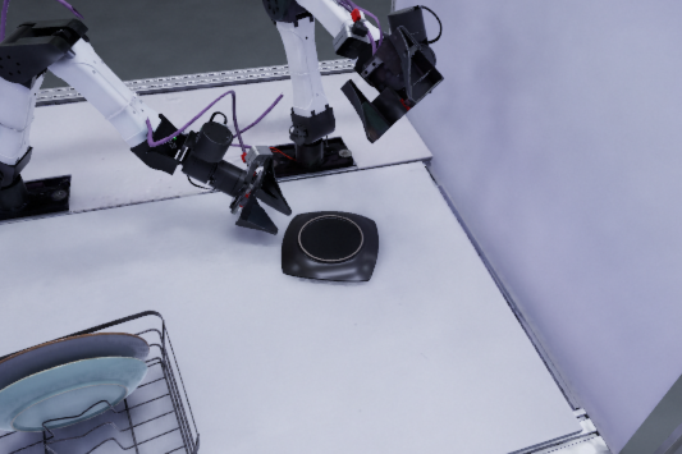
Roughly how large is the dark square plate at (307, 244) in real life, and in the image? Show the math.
Real size ~ 18.9 cm
Opposite edges: (282, 242), (378, 249)
Size in pixels = sqrt((378 - 282)**2 + (249 - 242)**2) = 96 px
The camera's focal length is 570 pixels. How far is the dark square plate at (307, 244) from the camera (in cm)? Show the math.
Distance = focal length * real size / size in pixels = 570 * 18.9 / 96 = 112.2 cm
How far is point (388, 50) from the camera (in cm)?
85.1
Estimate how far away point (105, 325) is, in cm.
82.9
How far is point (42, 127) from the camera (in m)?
1.35
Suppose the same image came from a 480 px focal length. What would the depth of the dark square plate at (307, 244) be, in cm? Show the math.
Distance = focal length * real size / size in pixels = 480 * 18.9 / 96 = 94.5 cm
